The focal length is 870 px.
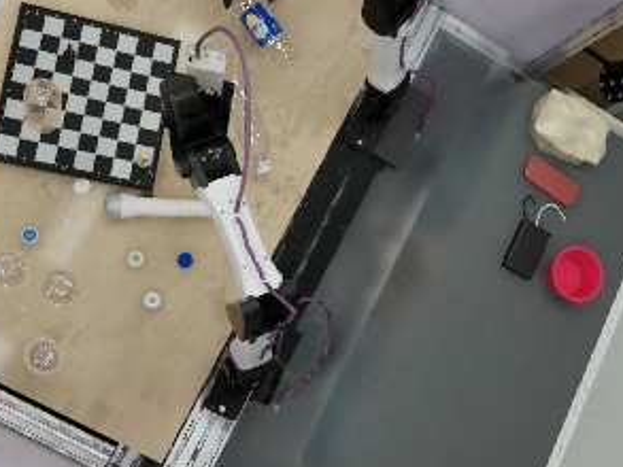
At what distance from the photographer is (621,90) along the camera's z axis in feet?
5.898

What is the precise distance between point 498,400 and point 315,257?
493mm

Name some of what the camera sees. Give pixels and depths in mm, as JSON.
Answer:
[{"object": "reddish-pink tub", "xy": [583, 268], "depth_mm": 1911}, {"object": "reddish rounded block", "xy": [547, 177], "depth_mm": 1918}]

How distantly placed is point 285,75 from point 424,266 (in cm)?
49.5

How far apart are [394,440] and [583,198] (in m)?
0.694

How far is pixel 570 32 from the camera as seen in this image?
1.809 metres

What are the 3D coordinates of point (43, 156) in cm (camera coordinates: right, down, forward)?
(-50.6, -14.7, 164.3)

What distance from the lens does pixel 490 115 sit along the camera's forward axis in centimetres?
192.2

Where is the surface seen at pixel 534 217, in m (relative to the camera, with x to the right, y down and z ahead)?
(0.492, -0.035, 1.915)

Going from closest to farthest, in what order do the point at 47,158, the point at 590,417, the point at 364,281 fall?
the point at 47,158 < the point at 364,281 < the point at 590,417

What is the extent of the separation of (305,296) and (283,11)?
60.2 centimetres

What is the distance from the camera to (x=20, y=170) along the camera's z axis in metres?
1.649

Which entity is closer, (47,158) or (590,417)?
(47,158)

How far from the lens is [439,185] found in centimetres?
186.6

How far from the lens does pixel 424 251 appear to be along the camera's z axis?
1836 millimetres

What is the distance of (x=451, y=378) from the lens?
1.812 metres

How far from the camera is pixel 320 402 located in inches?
68.25

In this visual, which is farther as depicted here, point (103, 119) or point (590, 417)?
point (590, 417)
